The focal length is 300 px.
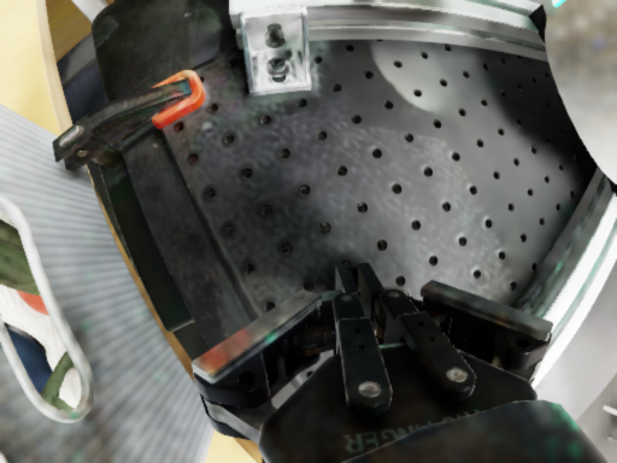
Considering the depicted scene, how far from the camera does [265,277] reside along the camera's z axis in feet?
0.57

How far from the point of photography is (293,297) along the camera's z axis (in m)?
0.12

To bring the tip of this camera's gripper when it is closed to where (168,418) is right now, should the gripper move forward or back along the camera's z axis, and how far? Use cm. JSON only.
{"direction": "back", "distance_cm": 3.2}

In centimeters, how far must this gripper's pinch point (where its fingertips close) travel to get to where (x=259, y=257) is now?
5.5

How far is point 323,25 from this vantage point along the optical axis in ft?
0.55

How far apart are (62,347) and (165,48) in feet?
0.77

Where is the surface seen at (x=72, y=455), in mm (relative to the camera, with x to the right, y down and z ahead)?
(-89, 84, 67)

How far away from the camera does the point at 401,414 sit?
67 mm

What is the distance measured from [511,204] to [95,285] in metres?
0.28

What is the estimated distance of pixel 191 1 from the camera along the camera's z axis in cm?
19.3

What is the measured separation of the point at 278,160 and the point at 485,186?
0.14 m

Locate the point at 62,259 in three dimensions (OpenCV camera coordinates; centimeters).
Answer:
(-13.4, 1.5, 12.6)

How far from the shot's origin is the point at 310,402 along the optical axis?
74 millimetres

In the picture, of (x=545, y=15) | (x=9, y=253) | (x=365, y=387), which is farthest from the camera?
(x=545, y=15)

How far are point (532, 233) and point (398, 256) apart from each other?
11.4 cm

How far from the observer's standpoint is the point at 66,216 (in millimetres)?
147

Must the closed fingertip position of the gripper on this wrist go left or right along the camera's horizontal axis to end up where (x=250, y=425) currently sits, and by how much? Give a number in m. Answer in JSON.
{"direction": "left", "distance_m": 0.042}

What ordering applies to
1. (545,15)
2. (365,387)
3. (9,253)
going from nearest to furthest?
(365,387) → (9,253) → (545,15)

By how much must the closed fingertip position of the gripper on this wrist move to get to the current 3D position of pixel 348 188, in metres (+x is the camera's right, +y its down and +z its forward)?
(-0.001, -0.053, 0.007)

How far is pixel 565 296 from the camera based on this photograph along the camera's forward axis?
143 mm

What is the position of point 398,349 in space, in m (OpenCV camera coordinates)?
(0.030, 0.040, 0.094)

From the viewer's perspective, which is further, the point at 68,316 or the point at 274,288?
the point at 274,288

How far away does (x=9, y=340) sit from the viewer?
6.7 centimetres

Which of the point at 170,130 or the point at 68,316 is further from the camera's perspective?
the point at 170,130

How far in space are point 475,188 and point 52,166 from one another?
11.26 inches

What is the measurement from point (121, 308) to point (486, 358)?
0.661 feet

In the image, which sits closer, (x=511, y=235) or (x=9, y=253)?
(x=9, y=253)
